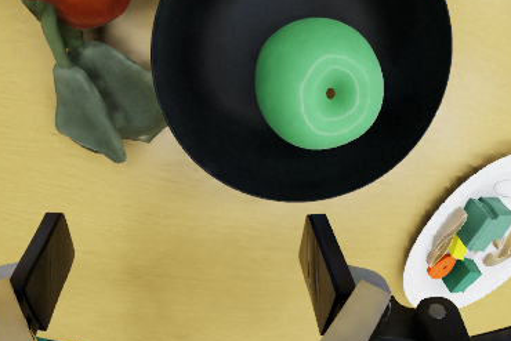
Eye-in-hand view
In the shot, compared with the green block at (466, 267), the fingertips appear higher.
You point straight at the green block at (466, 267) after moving 298 mm right and 179 mm down.
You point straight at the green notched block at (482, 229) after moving 274 mm right and 111 mm down.
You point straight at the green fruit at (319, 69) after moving 65 mm right and 41 mm up.
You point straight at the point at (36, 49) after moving 113 mm left and 39 mm up.
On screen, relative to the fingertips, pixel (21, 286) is lower.
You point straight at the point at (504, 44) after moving 265 mm right and 57 mm up.
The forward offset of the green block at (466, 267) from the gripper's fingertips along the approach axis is 109 mm.
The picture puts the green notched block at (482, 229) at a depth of 274 mm.
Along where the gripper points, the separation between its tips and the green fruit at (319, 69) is 60 mm.
